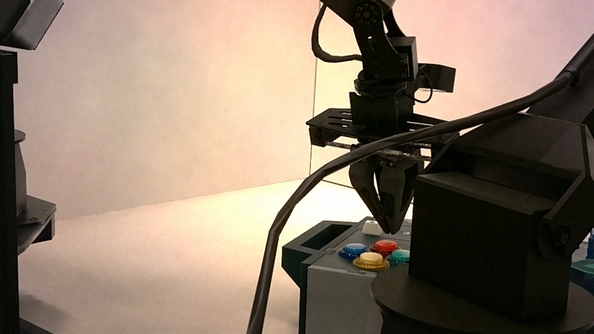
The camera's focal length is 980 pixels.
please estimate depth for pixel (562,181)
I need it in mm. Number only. 499
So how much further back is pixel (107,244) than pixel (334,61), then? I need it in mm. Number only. 224
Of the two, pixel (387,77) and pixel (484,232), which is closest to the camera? pixel (484,232)
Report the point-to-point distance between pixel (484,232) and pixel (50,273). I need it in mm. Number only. 721
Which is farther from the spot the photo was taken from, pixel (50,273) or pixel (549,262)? pixel (50,273)
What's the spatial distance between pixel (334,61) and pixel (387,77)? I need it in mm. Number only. 143
